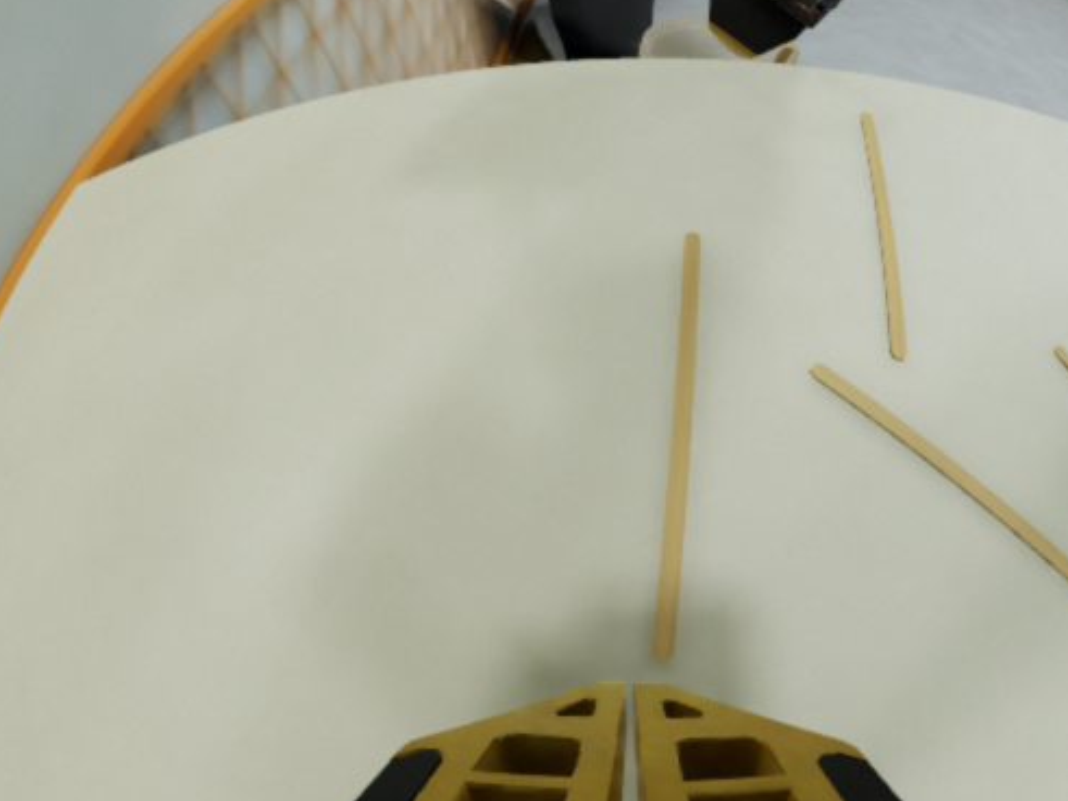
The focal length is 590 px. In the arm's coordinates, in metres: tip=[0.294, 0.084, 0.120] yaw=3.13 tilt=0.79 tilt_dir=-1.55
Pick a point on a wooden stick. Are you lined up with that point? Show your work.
Wooden stick: pixel (662, 617)
Going straight down, the gripper lands at: (636, 704)
Gap right in the picture ≈ 0.007 m
Gap up in the picture ≈ 0.021 m
Picture right, in the arm's axes = (cos(yaw), sin(yaw)) = (cos(3.13), sin(3.13)) = (-1.000, 0.012)
Picture up, in the arm's axes = (-sin(yaw), cos(yaw)) = (-0.012, -1.000)
Move = gap right · picture right + gap up · picture up = 0.007 · (-1.000, 0.012) + 0.021 · (-0.012, -1.000) = (-0.007, -0.021) m
New position = tip + move = (0.294, 0.084) + (-0.007, -0.021) = (0.287, 0.063) m
Distance to move = √((-0.007)² + (-0.021)²) = 0.022 m
Lined up (within 0.02 m)? 0.022 ≥ 0.02, so no
